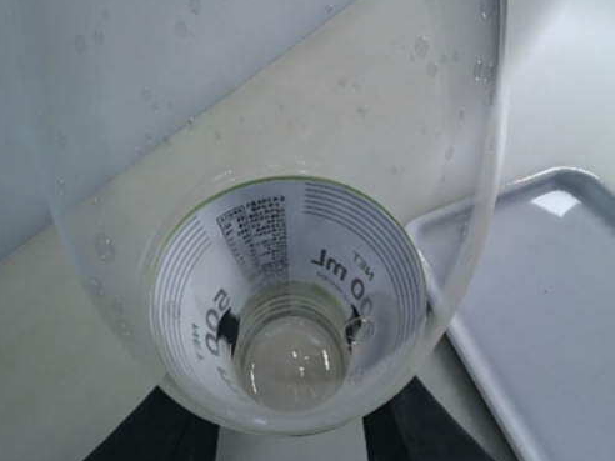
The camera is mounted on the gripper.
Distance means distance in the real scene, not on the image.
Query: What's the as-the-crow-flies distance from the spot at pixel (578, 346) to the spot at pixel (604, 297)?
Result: The spot at pixel (578, 346) and the spot at pixel (604, 297) are 1.9 in apart.
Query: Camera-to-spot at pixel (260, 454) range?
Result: The distance between the lens and the spot at pixel (260, 454) is 7.7 in.
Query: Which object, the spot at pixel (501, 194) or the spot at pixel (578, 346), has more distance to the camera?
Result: Between the spot at pixel (501, 194) and the spot at pixel (578, 346), the greater distance from the camera belongs to the spot at pixel (501, 194).
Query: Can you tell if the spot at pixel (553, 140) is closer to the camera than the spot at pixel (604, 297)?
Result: No
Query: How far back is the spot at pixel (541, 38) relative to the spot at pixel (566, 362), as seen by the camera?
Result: The depth of the spot at pixel (541, 38) exceeds that of the spot at pixel (566, 362) by 5.5 in.
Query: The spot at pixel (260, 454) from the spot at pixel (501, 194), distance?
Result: The Euclidean distance from the spot at pixel (260, 454) to the spot at pixel (501, 194) measures 12.6 in.
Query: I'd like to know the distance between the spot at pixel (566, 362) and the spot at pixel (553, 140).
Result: A straight line from the spot at pixel (566, 362) to the spot at pixel (553, 140) would be 8.9 in long.
